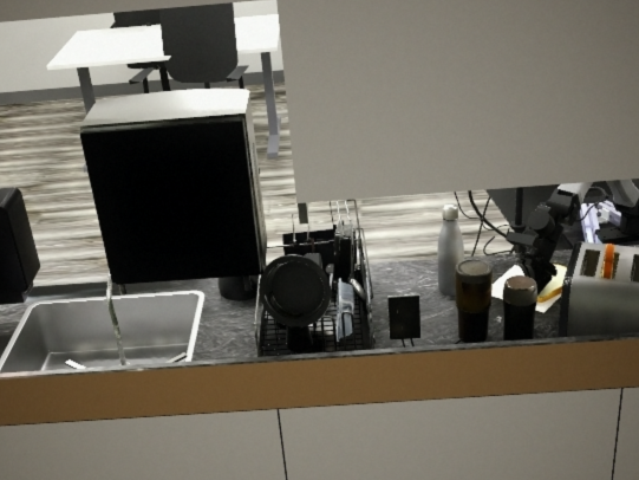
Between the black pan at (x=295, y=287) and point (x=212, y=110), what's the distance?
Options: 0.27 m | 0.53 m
0.53 m
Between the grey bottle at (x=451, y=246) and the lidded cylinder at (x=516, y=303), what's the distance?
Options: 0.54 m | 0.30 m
0.30 m
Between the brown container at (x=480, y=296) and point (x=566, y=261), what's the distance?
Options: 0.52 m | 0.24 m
0.52 m
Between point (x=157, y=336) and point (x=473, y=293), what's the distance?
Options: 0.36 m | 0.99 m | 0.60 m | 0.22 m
0.99 m
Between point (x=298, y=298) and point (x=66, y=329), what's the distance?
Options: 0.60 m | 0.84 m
0.84 m
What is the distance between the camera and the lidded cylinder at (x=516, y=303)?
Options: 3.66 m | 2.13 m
2.13 m
